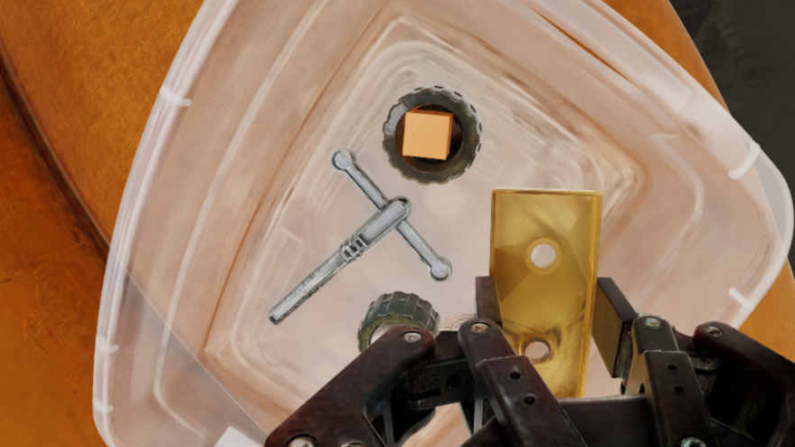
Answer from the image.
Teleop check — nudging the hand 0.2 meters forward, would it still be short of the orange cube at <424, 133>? no
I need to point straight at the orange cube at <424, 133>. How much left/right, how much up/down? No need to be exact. left 0.05 meters / up 0.05 meters
